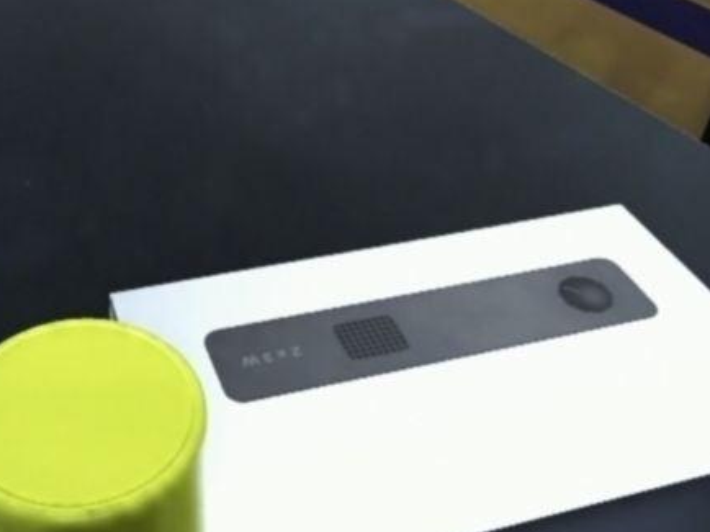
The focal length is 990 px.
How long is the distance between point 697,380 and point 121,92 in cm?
25.3

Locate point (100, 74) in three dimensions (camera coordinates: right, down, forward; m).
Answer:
(-0.110, -0.083, 0.414)

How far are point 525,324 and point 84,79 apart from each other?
0.236 metres

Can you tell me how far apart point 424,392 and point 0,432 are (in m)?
0.143

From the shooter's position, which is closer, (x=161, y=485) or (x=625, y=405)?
(x=161, y=485)

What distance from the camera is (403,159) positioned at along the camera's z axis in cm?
39.2

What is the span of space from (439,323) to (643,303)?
0.056m

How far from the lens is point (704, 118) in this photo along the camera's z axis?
1.468m

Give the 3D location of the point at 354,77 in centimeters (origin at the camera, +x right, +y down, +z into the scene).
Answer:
(-0.1, -8.3, 43.6)

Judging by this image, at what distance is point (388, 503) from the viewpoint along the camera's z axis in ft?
0.787

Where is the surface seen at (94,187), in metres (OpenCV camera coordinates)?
(-0.096, -0.029, 0.354)

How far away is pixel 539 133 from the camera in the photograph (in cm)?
41.8

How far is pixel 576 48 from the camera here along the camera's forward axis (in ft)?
5.141

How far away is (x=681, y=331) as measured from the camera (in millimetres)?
267

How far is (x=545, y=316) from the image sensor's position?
0.265 meters

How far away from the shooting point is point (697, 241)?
37.5 centimetres

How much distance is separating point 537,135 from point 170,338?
225 millimetres

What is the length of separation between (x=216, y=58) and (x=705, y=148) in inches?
8.09

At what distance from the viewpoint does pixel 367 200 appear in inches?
14.52
